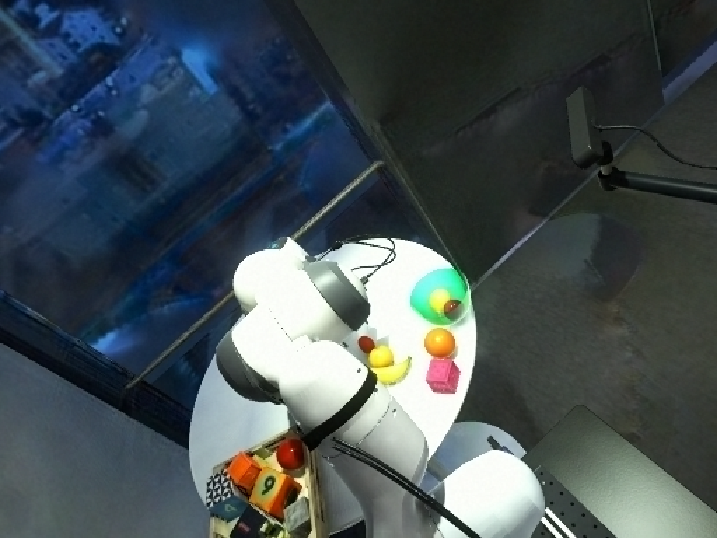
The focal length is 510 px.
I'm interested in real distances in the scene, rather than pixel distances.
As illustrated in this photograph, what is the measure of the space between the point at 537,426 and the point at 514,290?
72.8cm

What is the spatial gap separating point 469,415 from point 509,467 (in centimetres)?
173.4

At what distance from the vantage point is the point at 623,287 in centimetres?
227.9

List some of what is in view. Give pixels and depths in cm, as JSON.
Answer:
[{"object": "grey block", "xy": [300, 507], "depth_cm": 108.7}, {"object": "green bowl", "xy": [448, 280], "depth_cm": 129.9}, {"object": "pink block", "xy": [439, 369], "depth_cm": 113.3}, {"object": "red round toy", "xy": [287, 451], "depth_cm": 117.7}, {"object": "yellow banana", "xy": [391, 371], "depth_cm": 122.2}, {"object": "orange block", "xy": [269, 491], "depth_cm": 112.2}]

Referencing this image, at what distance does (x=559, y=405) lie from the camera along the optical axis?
6.869 ft

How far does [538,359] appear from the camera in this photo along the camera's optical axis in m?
2.272

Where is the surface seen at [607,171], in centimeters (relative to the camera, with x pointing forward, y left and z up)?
(80.7, -39.3, 15.4)

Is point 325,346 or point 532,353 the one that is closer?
point 325,346

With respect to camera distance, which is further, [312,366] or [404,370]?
[404,370]

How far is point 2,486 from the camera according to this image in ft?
4.003

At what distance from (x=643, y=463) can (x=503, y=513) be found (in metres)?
0.486

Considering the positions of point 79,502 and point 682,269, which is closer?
point 79,502

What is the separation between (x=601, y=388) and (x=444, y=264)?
1.095m

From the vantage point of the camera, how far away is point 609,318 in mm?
2221

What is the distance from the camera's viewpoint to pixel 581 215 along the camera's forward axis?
266.4 centimetres

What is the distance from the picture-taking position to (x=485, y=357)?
7.929 ft

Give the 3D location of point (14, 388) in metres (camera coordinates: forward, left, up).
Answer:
(1.530, 1.031, -0.359)

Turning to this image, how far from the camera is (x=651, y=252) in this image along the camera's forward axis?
2.318 m
